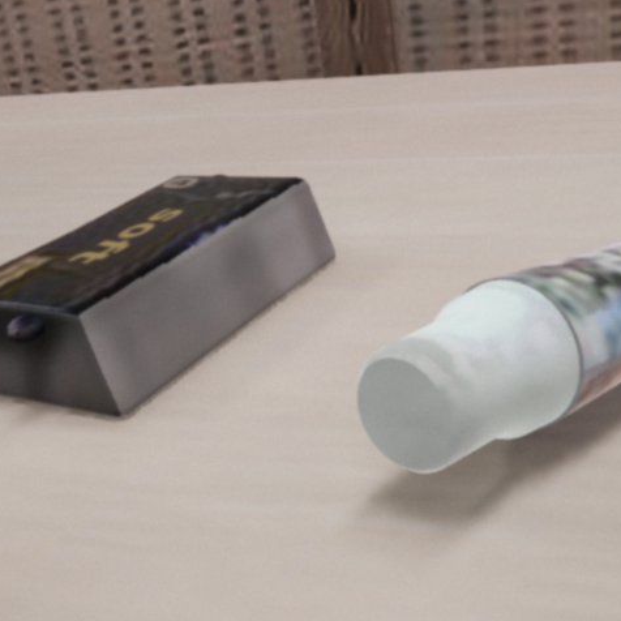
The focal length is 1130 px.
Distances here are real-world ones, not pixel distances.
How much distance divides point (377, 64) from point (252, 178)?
21.75 inches

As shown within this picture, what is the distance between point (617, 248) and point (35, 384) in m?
0.14

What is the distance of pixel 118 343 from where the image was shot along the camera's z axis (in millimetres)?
269

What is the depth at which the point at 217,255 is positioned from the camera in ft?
1.00

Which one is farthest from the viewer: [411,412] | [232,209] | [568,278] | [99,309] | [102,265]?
[232,209]

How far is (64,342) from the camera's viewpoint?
267 mm

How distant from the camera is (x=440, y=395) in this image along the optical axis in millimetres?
192

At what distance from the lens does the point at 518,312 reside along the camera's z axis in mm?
208

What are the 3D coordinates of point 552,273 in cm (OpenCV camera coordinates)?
(4.8, -0.7, 22.4)

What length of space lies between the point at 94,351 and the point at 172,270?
1.44 inches

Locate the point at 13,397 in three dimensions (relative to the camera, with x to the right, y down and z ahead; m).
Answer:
(-0.074, 0.022, 0.284)

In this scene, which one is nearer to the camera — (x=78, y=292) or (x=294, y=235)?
(x=78, y=292)

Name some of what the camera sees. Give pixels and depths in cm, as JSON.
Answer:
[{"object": "black box", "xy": [191, 261], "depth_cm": 29.7}]

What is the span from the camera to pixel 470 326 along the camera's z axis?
0.20 meters

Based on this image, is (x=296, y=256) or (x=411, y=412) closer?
(x=411, y=412)

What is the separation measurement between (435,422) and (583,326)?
39mm

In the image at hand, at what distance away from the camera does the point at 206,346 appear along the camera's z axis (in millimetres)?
293

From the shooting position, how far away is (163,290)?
11.26 inches
